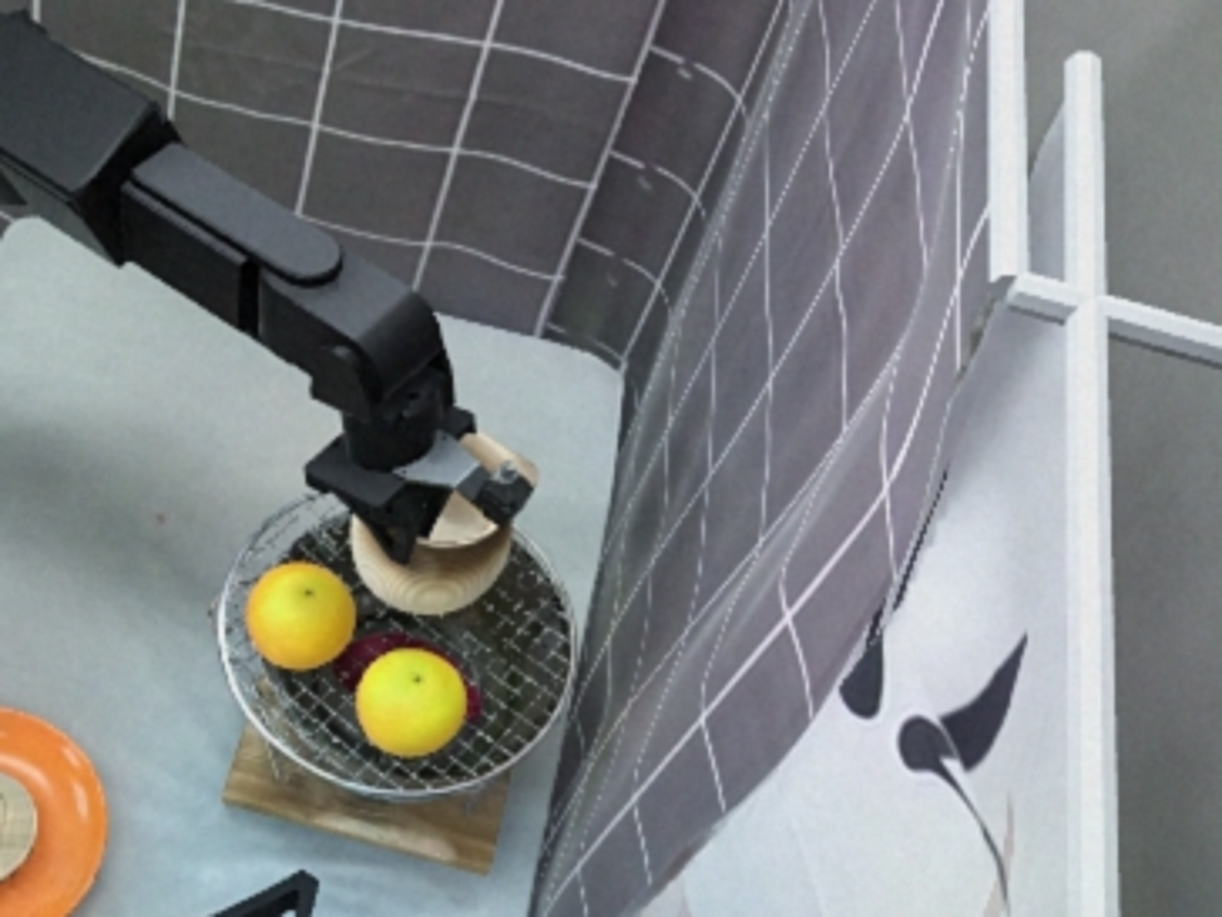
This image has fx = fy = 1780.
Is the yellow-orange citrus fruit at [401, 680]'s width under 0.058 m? no
